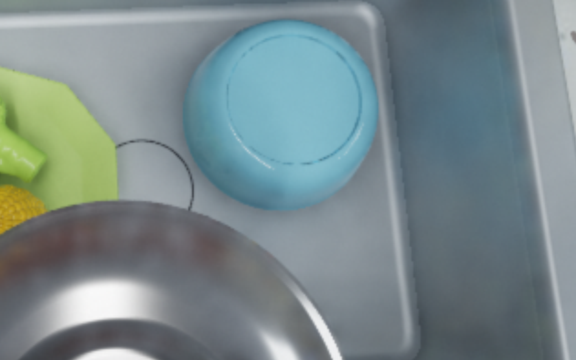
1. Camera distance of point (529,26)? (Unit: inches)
8.6 in.
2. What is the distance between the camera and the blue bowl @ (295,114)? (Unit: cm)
About 24.0 cm from the camera.
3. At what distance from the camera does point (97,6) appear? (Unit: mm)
I'd say 250 mm.
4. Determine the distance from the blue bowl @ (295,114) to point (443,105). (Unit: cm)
The distance is about 5.1 cm.
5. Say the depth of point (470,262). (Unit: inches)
Close to 9.3 in.
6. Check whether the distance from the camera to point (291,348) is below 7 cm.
no
